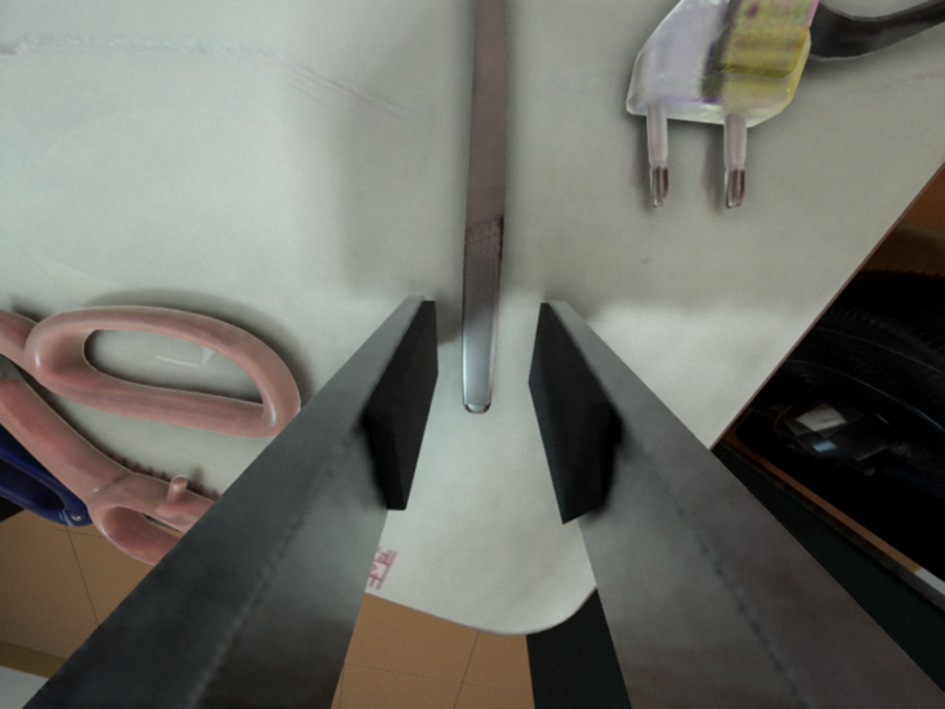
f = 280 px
**How far forward is the white power plug at 674,73, measured from the fingertips along where the gripper points? Measure in millimetres. Return JSON.**
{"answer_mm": 13}

**Along the tool's up/down axis, how far is the white power plug at 674,73 from the gripper's pointing line? Measure in millimetres. Return JSON. Count down as positive.**
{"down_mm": -57}

**Which way should you move, and how far in each direction, so you point directly at the point at 506,124? Measure in millimetres. Return JSON. Positive means right and down.**
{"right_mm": 4, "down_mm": -49}

**distance from camera to the point at 248,340? Measure in millimetres. Return JSON.**
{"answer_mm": 85}

**How far left or right should I steer the arm to line up with the point at 468,200? Measure in millimetres. Return JSON. Count right as positive.**
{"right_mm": -5}

**Compute the lateral displacement of the white power plug at 674,73 from the center of the fingertips. Measure in millimetres. Return JSON. Positive means right.**
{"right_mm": 39}

